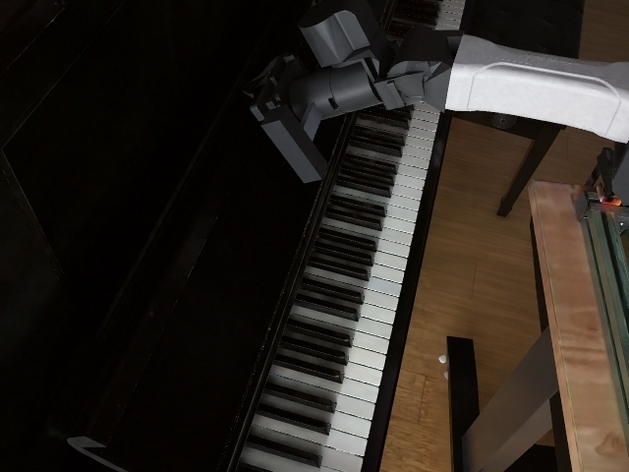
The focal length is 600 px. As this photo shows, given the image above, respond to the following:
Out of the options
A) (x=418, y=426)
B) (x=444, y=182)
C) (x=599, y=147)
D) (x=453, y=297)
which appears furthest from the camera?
(x=599, y=147)

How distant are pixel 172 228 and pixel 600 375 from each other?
2.017 ft

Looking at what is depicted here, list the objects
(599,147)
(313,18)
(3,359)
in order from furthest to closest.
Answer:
(599,147), (313,18), (3,359)

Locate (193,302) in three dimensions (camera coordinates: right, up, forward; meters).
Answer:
(-0.135, -0.074, 0.662)

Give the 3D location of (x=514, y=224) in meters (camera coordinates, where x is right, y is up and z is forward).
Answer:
(0.651, 0.037, 1.943)

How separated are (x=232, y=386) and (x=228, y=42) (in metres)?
0.446

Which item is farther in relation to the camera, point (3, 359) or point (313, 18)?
point (313, 18)

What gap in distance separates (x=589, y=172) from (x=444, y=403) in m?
1.064

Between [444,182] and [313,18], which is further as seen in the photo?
[444,182]

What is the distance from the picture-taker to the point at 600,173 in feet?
3.320

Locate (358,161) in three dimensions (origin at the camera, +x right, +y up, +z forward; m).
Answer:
(0.074, 0.125, 1.009)

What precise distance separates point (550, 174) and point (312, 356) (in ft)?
5.165

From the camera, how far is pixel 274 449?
72.0 cm

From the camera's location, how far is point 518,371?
1052mm

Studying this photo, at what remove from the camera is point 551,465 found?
1.350 metres

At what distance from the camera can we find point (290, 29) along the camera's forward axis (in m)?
0.839

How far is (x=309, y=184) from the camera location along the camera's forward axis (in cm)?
86.8

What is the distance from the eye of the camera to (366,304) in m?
0.857

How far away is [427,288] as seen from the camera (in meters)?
1.771

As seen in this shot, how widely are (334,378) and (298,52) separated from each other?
0.486 metres

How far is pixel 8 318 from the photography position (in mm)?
441

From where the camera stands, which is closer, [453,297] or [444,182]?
[453,297]

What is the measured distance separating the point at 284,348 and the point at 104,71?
1.462ft
